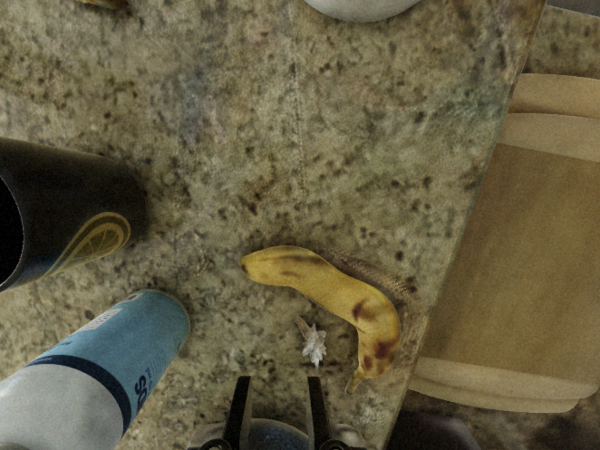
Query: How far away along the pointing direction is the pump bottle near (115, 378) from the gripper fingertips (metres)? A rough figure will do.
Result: I'd say 0.01 m.
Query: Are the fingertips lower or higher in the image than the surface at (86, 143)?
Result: In the image, the fingertips appear lower than the surface at (86, 143).
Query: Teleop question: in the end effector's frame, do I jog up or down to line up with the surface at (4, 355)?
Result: Move the gripper down.
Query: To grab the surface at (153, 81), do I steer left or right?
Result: Left, judging by the image.
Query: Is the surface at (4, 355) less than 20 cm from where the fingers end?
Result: no
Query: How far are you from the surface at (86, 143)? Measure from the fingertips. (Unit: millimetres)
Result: The gap is 238 mm.
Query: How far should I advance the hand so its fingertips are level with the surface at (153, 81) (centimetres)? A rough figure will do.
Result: Roughly 8 cm ahead of the tips.
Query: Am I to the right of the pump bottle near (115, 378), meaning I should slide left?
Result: yes
